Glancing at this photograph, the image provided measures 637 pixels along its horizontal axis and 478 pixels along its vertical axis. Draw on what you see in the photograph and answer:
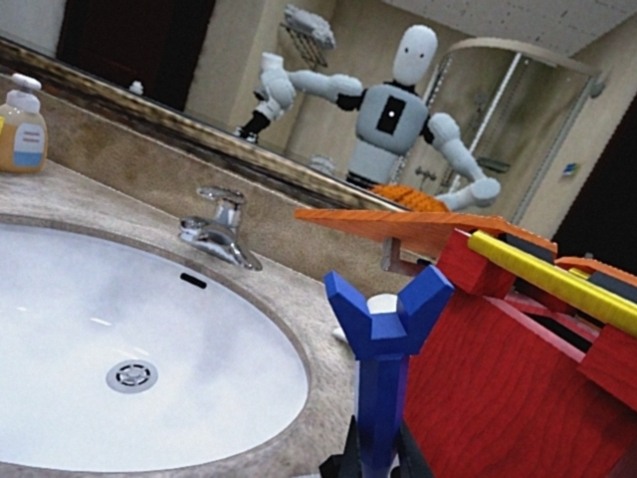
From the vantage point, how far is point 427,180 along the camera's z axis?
0.529 metres

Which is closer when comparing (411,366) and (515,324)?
(515,324)

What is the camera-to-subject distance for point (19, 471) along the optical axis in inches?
7.52

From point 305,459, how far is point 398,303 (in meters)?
0.222

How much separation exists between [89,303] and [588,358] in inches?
23.93

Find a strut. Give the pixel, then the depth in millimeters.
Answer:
(380, 346), 93 millimeters

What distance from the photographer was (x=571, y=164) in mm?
480

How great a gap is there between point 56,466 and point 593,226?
2.455 ft

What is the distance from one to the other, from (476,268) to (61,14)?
0.819 metres

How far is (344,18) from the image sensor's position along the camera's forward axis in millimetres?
511

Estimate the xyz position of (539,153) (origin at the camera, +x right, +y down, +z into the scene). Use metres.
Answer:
(0.350, -0.134, 0.486)

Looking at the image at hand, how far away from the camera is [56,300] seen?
0.500 metres

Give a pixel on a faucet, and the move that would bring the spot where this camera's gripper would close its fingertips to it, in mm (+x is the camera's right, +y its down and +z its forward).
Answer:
(226, 203), offset (-162, -120, 391)

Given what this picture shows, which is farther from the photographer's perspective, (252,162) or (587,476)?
(252,162)

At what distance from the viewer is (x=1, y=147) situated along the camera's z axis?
1.748ft

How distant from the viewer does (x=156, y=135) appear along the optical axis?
65.7 centimetres

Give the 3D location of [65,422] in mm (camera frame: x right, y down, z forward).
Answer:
(-279, 204, 377)

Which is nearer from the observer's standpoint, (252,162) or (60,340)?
(60,340)

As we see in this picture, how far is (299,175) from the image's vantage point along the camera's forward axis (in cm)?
56.1
